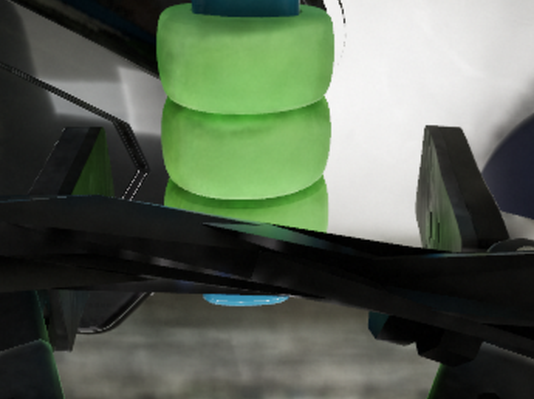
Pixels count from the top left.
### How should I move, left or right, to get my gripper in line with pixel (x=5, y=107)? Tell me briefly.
In this image, pixel (x=5, y=107) sits on the gripper's left.

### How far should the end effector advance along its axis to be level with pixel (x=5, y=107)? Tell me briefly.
Along where the gripper points, the separation between its tips and pixel (x=5, y=107) is 3 cm.

